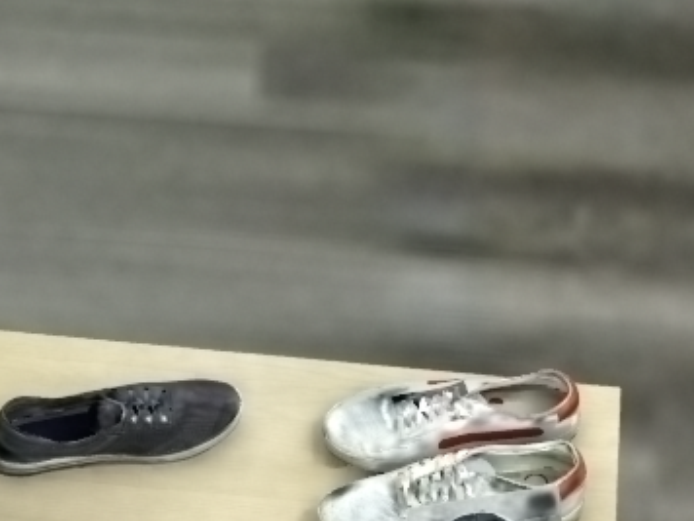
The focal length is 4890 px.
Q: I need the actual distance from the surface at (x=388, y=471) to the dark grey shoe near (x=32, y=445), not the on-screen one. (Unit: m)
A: roughly 0.33 metres
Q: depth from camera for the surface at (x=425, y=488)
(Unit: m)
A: 4.43 metres or so.
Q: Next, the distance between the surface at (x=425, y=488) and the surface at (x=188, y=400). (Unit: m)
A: approx 0.24 metres
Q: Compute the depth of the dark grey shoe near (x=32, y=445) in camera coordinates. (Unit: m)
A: The dark grey shoe near (x=32, y=445) sits about 4.42 metres away.
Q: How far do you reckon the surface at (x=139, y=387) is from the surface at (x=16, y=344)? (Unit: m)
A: The distance is about 0.15 metres.
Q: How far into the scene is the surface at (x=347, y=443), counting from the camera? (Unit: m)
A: Around 4.47 metres.
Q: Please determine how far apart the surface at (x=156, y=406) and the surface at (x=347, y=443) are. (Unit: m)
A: Roughly 0.18 metres in a straight line.
